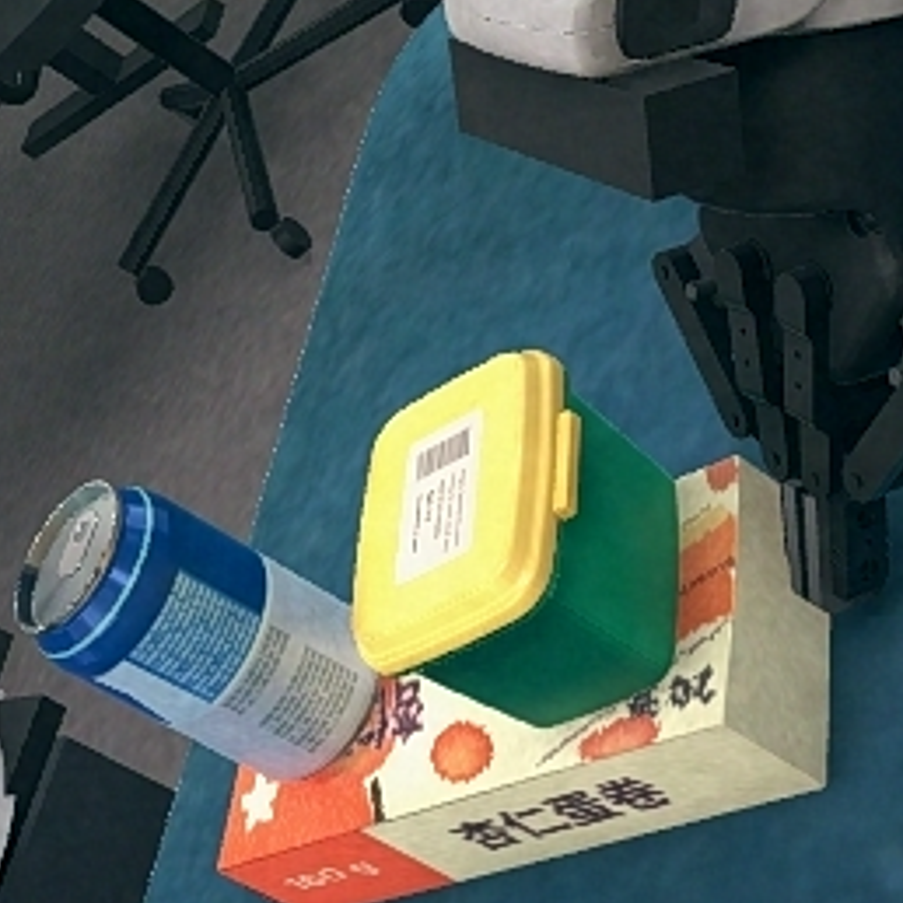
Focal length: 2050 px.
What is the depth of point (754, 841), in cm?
57.8
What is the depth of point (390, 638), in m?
0.565
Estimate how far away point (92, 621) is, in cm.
63.2
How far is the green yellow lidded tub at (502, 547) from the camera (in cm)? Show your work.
Actual size ≈ 10.6 cm
Opposite edges: (516, 353), (516, 721)
Size in the image = 721 − 353 = 368 px
Depth = focal length × actual size ÷ size in the image = 2050 × 10.6 ÷ 368 = 59.0 cm
